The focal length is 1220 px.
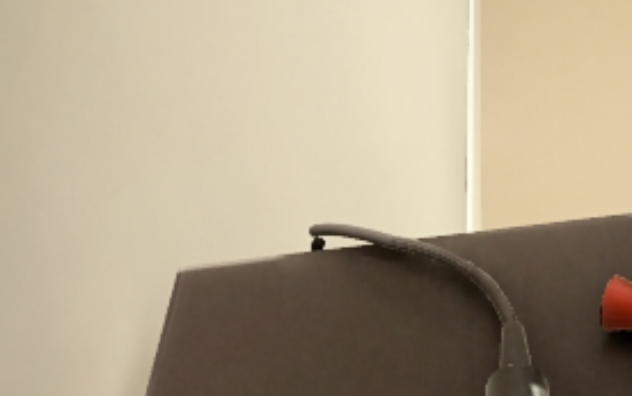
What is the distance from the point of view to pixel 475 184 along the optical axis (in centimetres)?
159.1

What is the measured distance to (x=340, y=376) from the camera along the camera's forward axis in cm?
36.3

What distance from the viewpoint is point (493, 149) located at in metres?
1.74

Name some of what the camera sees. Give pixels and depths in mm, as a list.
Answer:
- grey cord (360,234): 406 mm

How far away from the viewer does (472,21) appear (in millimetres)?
1905

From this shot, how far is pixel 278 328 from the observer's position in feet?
1.27

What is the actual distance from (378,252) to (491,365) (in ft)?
0.23

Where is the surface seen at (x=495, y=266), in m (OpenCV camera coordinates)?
(0.057, 0.022, 0.386)

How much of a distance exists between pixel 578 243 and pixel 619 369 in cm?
5.9

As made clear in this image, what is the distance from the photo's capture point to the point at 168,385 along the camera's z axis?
37.9cm

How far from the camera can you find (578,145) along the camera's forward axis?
169.7 centimetres

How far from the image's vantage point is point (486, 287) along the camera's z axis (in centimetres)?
36.9

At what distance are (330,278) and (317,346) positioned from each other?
0.03 m

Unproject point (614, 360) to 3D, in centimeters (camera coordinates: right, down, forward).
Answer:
(8.5, 4.6, 34.1)
